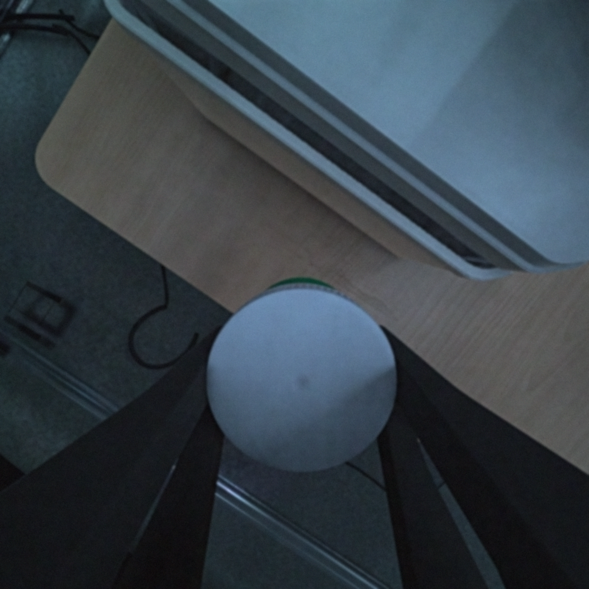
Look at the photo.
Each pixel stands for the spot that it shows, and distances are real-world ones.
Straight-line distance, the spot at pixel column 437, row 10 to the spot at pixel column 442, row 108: 3.1 cm.
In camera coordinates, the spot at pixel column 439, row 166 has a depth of 11.4 cm.
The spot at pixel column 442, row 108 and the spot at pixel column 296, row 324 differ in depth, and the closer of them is the spot at pixel column 296, row 324.
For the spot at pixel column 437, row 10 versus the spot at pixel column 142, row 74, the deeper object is the spot at pixel column 142, row 74.
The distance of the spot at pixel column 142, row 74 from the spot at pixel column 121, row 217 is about 11.8 cm.
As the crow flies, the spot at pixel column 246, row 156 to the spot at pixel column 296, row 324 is 24.5 cm.
